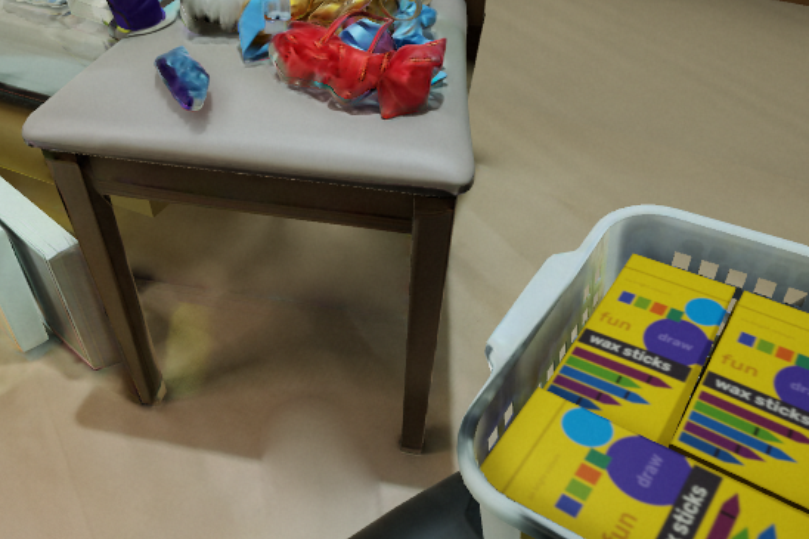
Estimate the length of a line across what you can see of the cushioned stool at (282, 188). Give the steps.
Actual size ≈ 41.1 cm
Opposite edges: (50, 170), (457, 203)
Size in the image = √((457 − 50)² + (203 − 170)²) = 408 px
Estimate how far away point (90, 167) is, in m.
0.739
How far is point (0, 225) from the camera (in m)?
0.958
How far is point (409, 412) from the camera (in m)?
0.886
